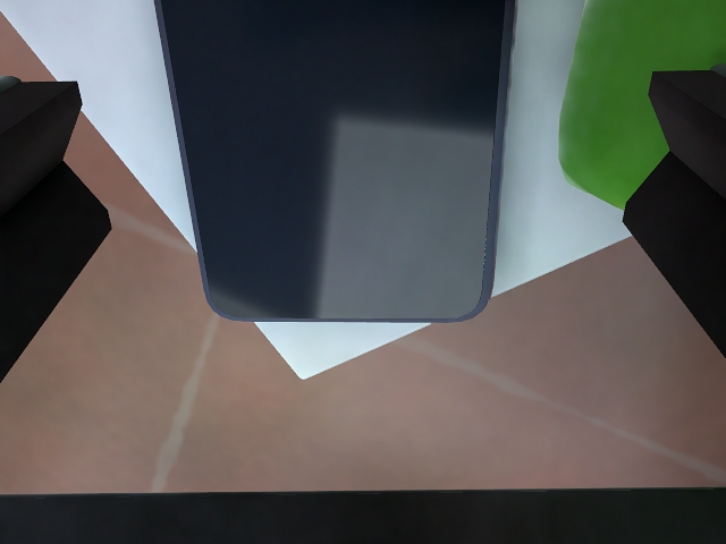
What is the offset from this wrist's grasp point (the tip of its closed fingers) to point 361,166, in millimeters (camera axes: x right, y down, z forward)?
(-1, -2, 48)

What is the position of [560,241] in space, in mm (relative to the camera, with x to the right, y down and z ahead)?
(49, -7, 165)

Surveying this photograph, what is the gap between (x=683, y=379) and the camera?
1.816 ft

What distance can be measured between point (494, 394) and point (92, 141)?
15.85 inches

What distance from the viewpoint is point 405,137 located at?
5.65 inches

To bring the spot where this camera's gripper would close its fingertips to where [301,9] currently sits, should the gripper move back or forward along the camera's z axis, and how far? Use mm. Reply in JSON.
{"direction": "forward", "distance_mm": 32}

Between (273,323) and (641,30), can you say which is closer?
(641,30)

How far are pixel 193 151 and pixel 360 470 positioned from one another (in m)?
0.555

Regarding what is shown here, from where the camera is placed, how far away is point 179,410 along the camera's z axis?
65.6 centimetres

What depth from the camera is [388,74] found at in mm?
137

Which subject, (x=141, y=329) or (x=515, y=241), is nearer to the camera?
(x=515, y=241)

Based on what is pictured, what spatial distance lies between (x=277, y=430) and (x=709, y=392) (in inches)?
15.36

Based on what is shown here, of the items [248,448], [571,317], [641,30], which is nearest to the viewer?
[641,30]

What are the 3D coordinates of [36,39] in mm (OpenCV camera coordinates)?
(-76, -54, 154)

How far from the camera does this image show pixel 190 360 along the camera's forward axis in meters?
0.624

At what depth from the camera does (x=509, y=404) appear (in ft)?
1.942

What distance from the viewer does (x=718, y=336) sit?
0.226 feet

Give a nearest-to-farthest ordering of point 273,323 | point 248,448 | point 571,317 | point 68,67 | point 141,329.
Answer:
point 68,67, point 273,323, point 571,317, point 141,329, point 248,448

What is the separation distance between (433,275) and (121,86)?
8.7cm

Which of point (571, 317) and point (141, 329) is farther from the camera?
point (141, 329)

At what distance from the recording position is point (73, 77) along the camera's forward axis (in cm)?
15.8

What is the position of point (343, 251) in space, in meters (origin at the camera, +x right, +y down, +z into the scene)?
(-0.005, -0.005, 0.160)

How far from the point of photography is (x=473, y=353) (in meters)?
0.573

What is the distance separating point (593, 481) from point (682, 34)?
0.595m

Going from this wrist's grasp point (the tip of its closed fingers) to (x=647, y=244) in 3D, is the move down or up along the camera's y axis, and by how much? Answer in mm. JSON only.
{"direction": "down", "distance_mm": 19}

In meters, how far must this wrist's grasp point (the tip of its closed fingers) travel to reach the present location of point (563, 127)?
0.050

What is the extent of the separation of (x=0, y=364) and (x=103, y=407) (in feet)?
2.154
